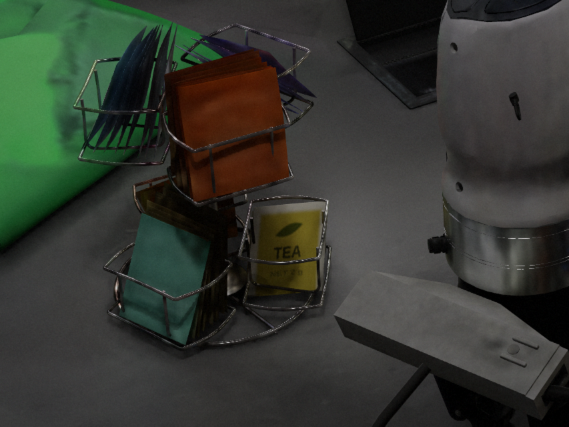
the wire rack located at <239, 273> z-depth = 1.5 metres.
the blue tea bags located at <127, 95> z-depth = 1.4 metres.
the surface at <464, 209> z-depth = 1.2 metres.
